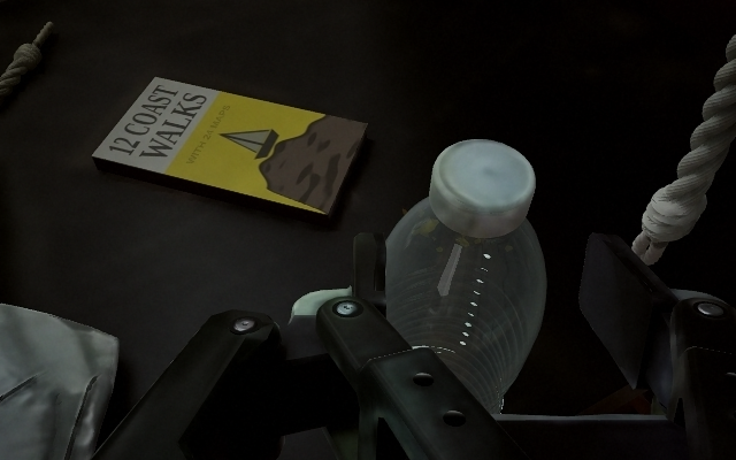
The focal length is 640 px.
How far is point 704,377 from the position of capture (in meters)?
0.093

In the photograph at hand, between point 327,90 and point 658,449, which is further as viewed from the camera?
point 327,90

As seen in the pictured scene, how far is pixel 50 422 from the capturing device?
30.7cm

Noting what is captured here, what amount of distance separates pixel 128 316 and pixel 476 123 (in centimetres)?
28.5

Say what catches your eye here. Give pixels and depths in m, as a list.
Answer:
- book (140,146): 0.451 m
- white rope (674,211): 0.229 m
- cord (23,60): 0.512 m

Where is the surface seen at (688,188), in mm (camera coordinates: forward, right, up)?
(221, 110, 14)

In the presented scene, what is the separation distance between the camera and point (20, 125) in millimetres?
483

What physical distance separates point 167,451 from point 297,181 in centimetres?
35.5

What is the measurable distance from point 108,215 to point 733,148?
45.2 centimetres

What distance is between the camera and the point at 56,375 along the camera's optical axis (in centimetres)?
32.3

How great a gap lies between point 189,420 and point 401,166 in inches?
15.12

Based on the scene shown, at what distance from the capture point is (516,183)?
0.180 m

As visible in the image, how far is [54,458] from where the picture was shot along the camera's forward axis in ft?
0.970

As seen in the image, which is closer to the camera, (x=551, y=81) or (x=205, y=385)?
(x=205, y=385)

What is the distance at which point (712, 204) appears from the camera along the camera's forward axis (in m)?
0.446

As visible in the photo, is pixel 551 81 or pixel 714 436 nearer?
pixel 714 436

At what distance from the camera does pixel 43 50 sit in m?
0.541

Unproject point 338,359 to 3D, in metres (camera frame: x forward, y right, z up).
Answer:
(0.109, -0.005, -0.022)
